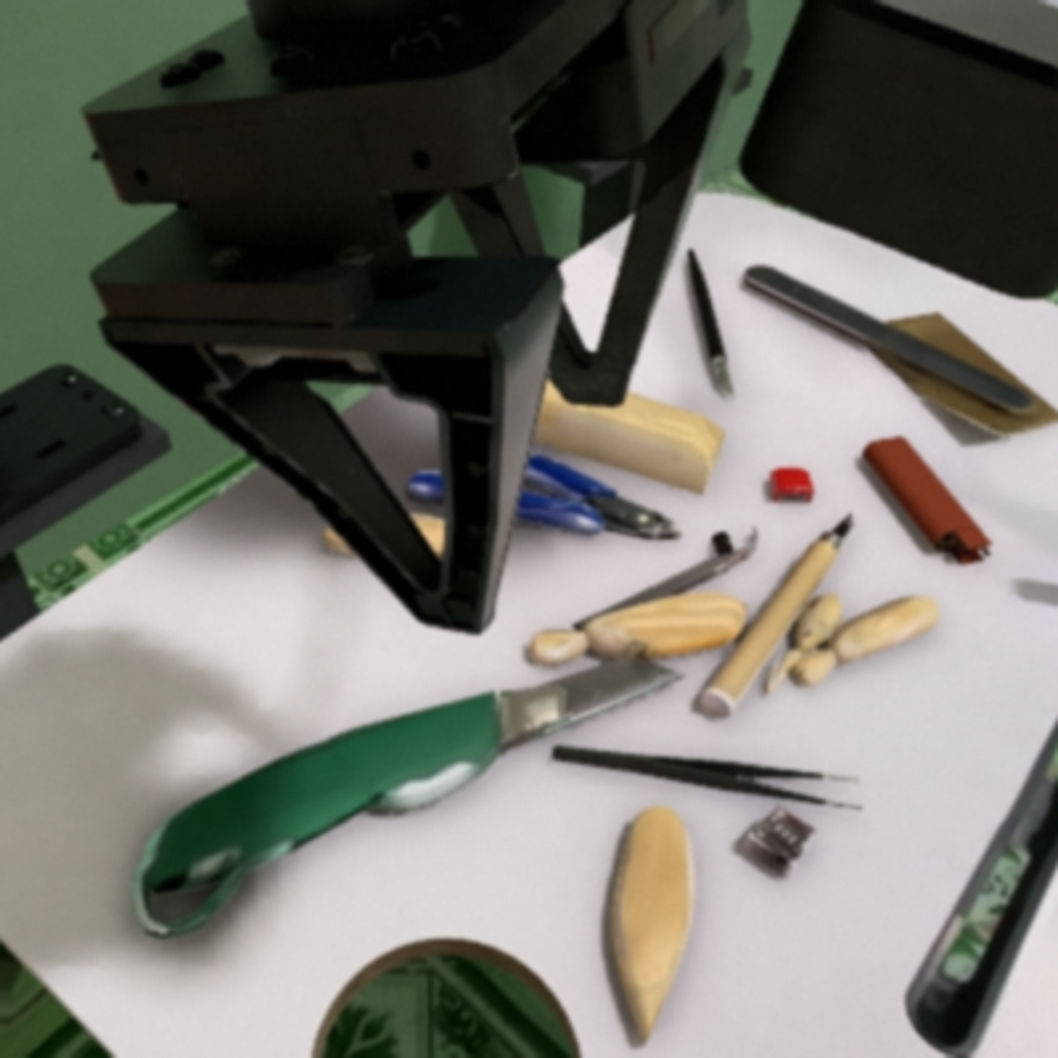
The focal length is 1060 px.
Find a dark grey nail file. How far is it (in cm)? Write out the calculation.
Position in the image: (834, 318)
Endpoints: (748, 269), (1036, 413)
Apparent size = sqrt((1036 - 748)^2 + (413 - 269)^2) = 322 px
Actual size: about 17.0 cm
Depth = focal length * actual size / apparent size = 1060 * 17.0 / 322 = 56.0 cm
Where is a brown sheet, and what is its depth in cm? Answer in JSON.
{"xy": [942, 337], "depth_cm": 56.0}
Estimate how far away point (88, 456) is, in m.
0.489
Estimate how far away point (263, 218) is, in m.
0.141
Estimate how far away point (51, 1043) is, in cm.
55.9
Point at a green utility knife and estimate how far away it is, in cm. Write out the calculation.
Position in the image: (292, 794)
Endpoints: (370, 722), (415, 807)
Apparent size = sqrt((415 - 370)^2 + (807 - 722)^2) = 96 px
Actual size: about 3.5 cm
Depth = focal length * actual size / apparent size = 1060 * 3.5 / 96 = 38.6 cm
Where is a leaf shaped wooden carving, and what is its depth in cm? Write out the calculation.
Position in the image: (651, 895)
Endpoints: (634, 1017), (669, 809)
Apparent size = sqrt((669 - 634)^2 + (1017 - 809)^2) = 211 px
Actual size: about 6.8 cm
Depth = focal length * actual size / apparent size = 1060 * 6.8 / 211 = 34.2 cm
